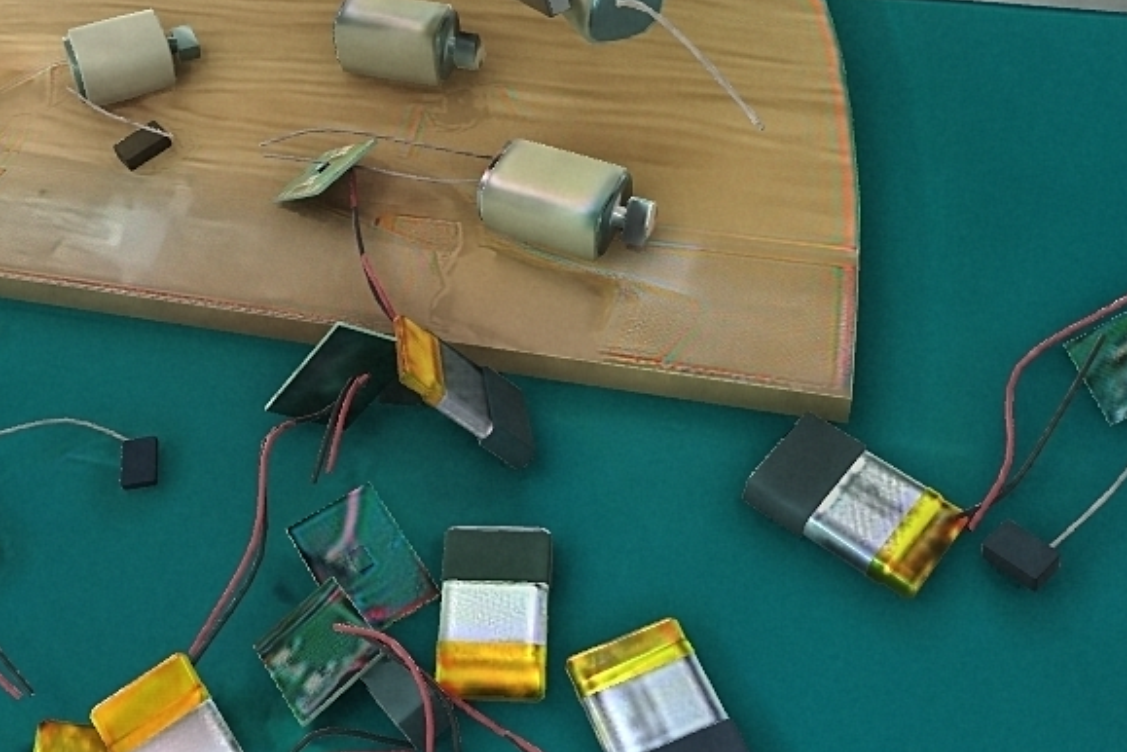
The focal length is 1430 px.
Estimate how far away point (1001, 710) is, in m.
0.23
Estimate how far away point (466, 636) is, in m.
0.24
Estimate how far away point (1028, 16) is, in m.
0.32
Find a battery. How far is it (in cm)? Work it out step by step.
Position in the image: (662, 708)
Edge pixels: (601, 749), (718, 699)
Size in the image = √((718 − 601)² + (749 − 699)²) = 127 px
True size ≈ 2.1 cm
Depth = focal length × true size ÷ size in the image = 1430 × 2.1 ÷ 127 = 23.6 cm
